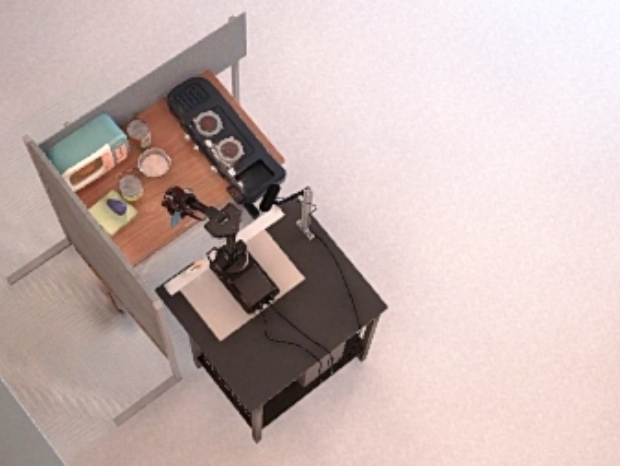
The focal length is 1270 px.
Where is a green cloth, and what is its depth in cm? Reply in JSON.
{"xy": [109, 221], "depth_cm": 388.4}
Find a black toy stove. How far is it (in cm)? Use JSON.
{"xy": [236, 163], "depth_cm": 397.1}
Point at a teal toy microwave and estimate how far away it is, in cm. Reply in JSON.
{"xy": [89, 155], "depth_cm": 379.9}
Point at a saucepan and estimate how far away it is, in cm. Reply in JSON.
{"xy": [151, 161], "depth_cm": 397.8}
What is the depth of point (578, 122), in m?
4.99
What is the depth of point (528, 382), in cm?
459.7
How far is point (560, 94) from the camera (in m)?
5.02
